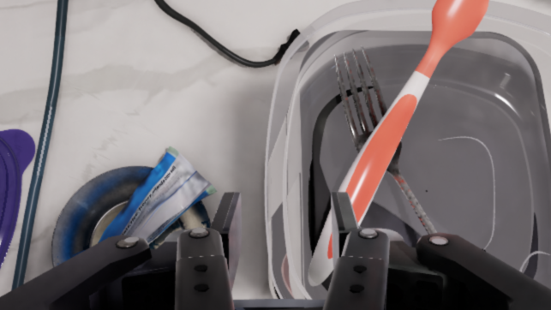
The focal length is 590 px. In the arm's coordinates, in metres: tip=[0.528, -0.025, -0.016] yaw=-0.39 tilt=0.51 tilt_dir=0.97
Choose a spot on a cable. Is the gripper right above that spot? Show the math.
Cable: at (38, 159)
Spot straight below the gripper: (278, 229)
Gap right in the image ≈ -0.178 m
Gap up in the image ≈ 0.081 m
Image right, in the arm's axes = (cos(yaw), sin(yaw)) = (cos(-0.39), sin(-0.39)) = (0.925, -0.380)
Image up, in the arm's axes = (-sin(yaw), cos(yaw)) = (0.380, 0.925)
Move = gap right × image right + gap up × image up = -0.178 × (0.925, -0.380) + 0.081 × (0.380, 0.925) = (-0.134, 0.143) m
Goal = tip + move = (0.528, -0.025) + (-0.134, 0.143) = (0.394, 0.118) m
Distance to move = √((-0.134)² + 0.143²) = 0.196 m
Lined up (within 0.02 m)? 0.196 ≥ 0.02, so no
